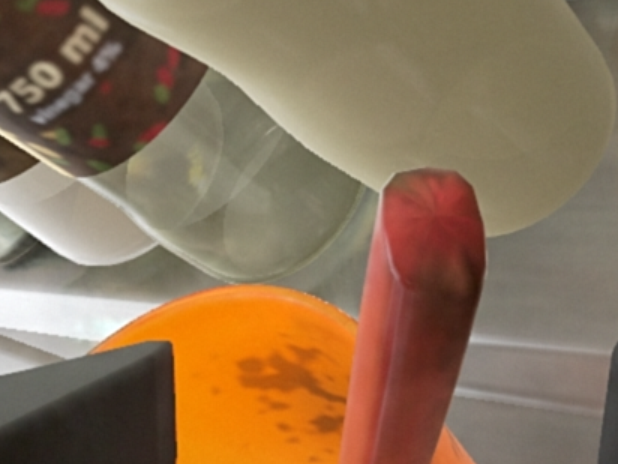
**Question:** Looking at the gripper, is the surface at (447, 454) off to its left or its right? Reply in plain English.
**Answer:** Relative to my fingers, the surface at (447, 454) is on my right.

